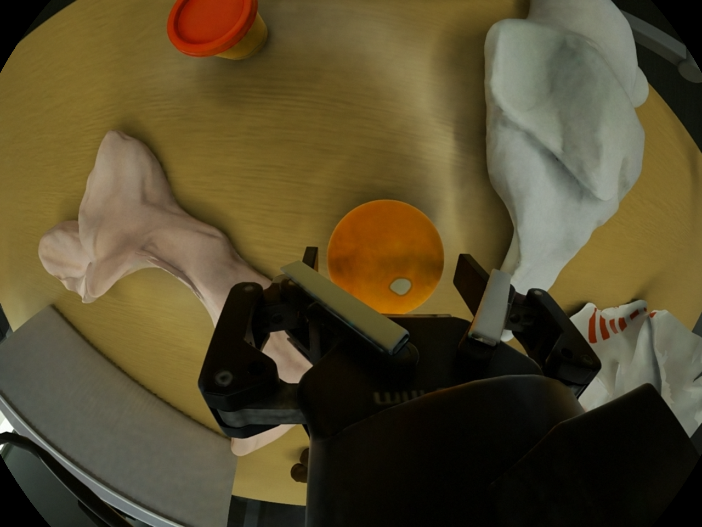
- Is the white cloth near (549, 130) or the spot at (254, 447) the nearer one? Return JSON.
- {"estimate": "white cloth near (549, 130)"}
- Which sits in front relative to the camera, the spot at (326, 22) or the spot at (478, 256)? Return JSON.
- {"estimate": "spot at (326, 22)"}
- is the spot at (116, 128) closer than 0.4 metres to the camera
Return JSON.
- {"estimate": true}
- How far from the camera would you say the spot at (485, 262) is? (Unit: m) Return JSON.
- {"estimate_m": 0.212}
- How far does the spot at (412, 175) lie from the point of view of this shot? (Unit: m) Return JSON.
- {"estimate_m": 0.181}
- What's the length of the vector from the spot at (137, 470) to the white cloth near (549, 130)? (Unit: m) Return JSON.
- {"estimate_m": 0.473}
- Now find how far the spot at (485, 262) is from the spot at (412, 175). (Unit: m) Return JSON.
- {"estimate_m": 0.097}
